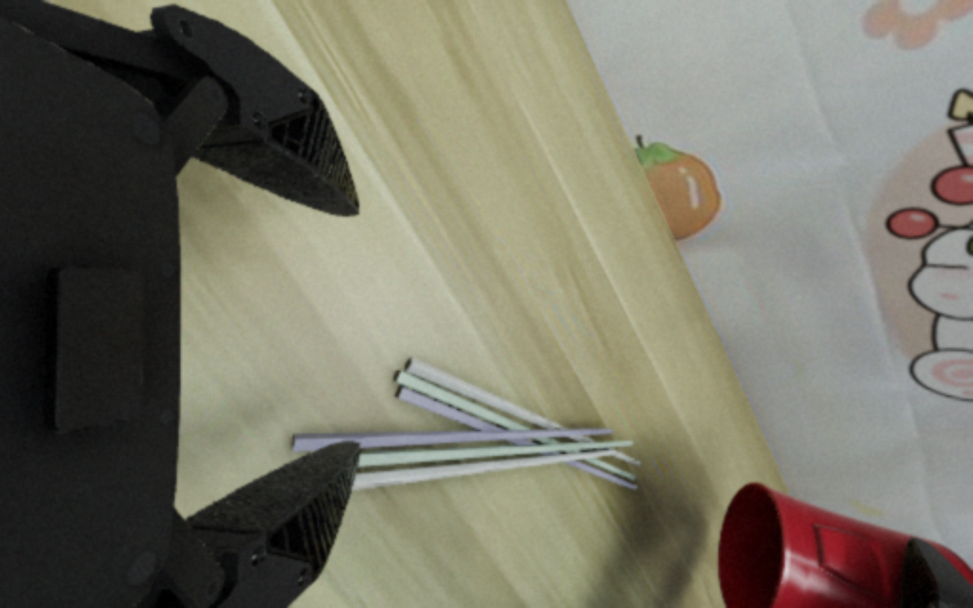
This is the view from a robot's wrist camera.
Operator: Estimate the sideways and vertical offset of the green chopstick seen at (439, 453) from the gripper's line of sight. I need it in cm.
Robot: right by 0.8 centimetres, then down by 8.3 centimetres
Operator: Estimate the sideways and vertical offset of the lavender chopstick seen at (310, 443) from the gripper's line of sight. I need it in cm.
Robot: left by 5.0 centimetres, then down by 6.5 centimetres
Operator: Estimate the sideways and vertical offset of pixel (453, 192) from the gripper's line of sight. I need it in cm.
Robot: right by 0.9 centimetres, then up by 9.3 centimetres
